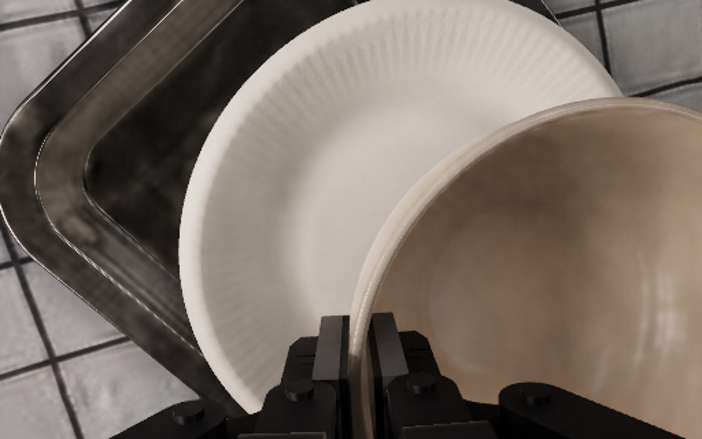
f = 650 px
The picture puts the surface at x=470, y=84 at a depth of 23.5 cm.
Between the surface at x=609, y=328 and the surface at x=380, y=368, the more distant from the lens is the surface at x=609, y=328.
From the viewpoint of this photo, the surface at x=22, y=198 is 20.6 cm away.
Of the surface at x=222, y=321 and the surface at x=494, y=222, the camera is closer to the surface at x=494, y=222.
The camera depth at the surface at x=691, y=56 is 26.9 cm.
